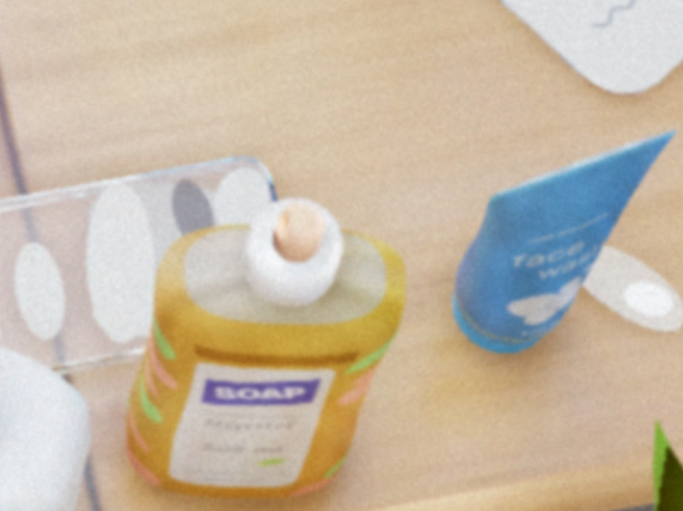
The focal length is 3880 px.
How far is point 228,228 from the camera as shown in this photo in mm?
1277

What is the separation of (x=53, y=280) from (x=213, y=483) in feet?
0.332

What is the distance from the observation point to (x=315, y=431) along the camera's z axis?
1.357m

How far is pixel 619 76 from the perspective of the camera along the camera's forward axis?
1504 mm

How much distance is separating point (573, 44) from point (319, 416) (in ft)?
0.775

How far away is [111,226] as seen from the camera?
4.751ft

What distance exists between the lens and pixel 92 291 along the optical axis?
1.438 m

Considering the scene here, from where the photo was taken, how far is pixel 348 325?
127.1 centimetres

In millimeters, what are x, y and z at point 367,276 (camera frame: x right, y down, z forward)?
(9, 7, 1273)

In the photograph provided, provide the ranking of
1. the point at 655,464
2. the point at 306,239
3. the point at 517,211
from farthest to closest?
1. the point at 517,211
2. the point at 306,239
3. the point at 655,464

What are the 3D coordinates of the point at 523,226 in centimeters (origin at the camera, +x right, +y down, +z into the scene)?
(6.3, -1.0, 134.1)

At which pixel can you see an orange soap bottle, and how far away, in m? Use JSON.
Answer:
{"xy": [204, 388], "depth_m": 1.312}

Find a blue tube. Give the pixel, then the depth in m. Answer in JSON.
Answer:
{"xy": [514, 295], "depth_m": 1.394}

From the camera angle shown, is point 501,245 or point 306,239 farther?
point 501,245

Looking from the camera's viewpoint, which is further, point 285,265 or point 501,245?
point 501,245

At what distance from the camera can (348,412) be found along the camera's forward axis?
1350 millimetres

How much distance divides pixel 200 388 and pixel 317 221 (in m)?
0.108

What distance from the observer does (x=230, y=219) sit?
1455 millimetres

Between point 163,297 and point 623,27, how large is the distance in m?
0.311
